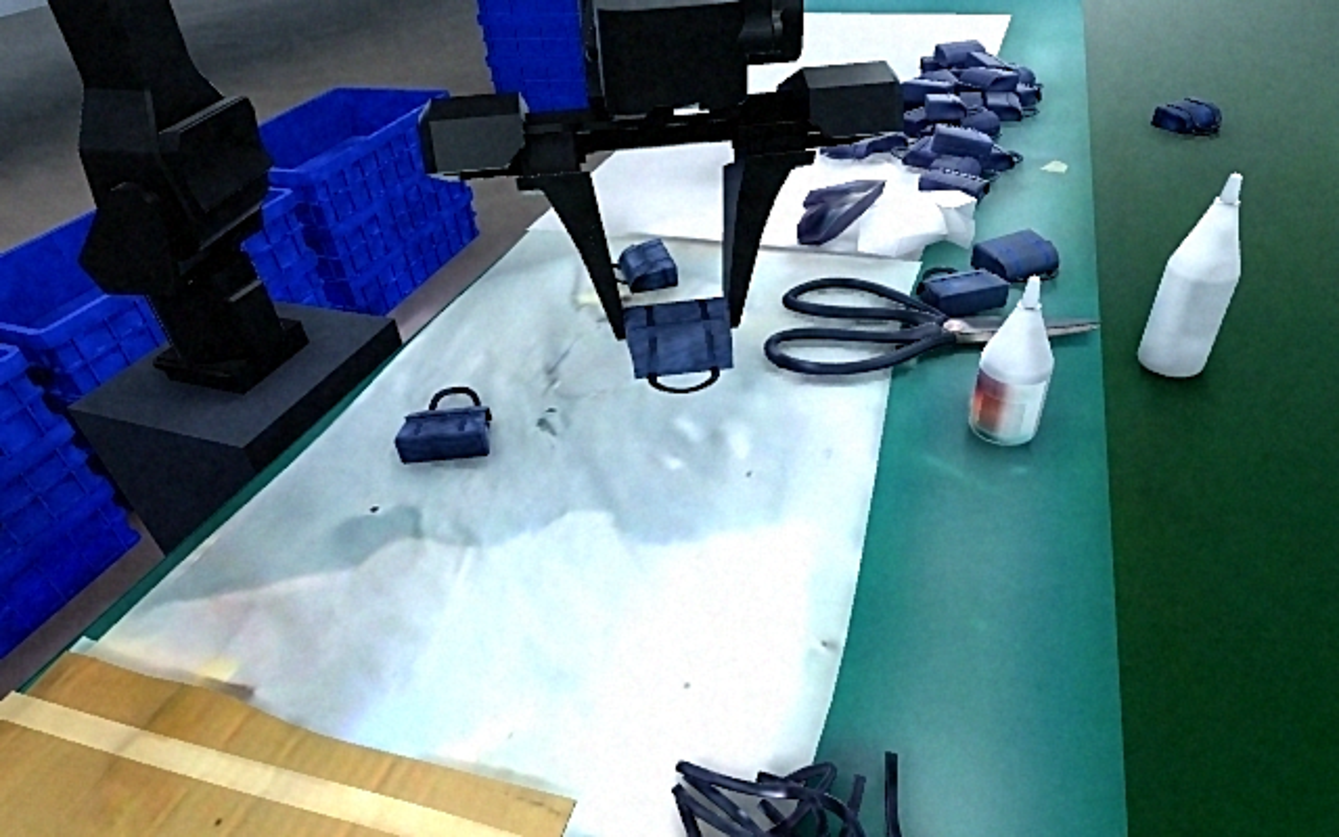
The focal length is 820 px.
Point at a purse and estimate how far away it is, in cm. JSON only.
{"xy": [706, 325], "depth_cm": 33.6}
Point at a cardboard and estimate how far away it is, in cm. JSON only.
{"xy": [63, 683], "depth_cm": 32.7}
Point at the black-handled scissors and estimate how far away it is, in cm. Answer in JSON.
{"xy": [917, 337], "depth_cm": 46.3}
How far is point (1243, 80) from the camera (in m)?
0.786
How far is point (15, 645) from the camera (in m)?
1.317
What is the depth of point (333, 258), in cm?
191.0
